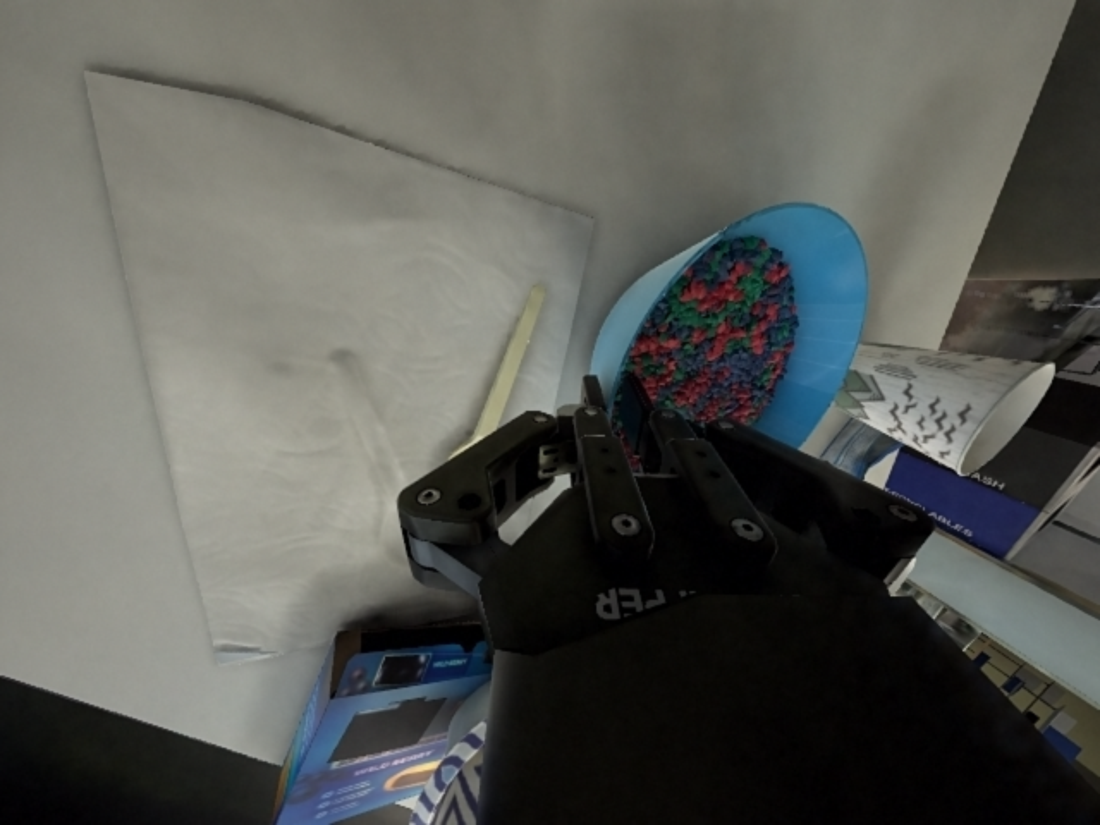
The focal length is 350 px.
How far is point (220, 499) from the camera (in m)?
0.165
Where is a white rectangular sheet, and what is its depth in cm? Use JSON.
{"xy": [325, 384], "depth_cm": 16.2}
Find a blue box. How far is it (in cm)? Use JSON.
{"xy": [413, 702], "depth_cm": 22.6}
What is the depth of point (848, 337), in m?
0.210
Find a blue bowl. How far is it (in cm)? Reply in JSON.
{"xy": [832, 250], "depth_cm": 17.8}
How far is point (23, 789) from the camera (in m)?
0.448
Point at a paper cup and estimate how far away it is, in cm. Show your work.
Position in the image: (942, 387)
Opposite edges: (935, 459), (946, 351)
Size in the image = sqrt((946 - 935)^2 + (459 - 351)^2) = 109 px
Real size: about 8.0 cm
Distance = focal length * real size / size in the image = 350 * 8.0 / 109 = 25.7 cm
